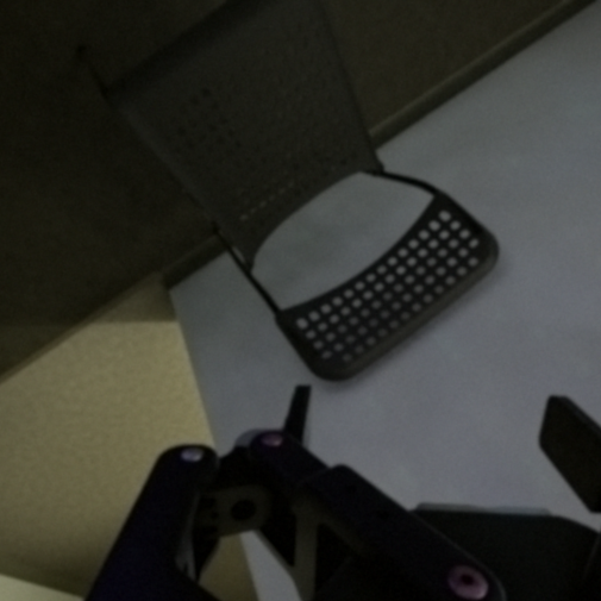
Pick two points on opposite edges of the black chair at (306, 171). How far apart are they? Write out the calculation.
Physical span ≈ 57.1 cm
Opposite edges: (195, 22), (423, 327)
Span in the image = √((423 − 195)² + (327 − 22)²) = 381 px
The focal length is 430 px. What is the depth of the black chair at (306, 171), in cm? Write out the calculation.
Distance from the camera = focal length × physical span / span in the image = 430 × 57.1 / 381 = 64.4 cm
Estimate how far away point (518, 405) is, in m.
0.546
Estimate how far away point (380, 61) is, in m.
1.172
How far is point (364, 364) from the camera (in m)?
0.663
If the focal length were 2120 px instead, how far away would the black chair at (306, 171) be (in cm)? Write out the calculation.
Distance from the camera = focal length × physical span / span in the image = 2120 × 57.1 / 381 = 317.7 cm
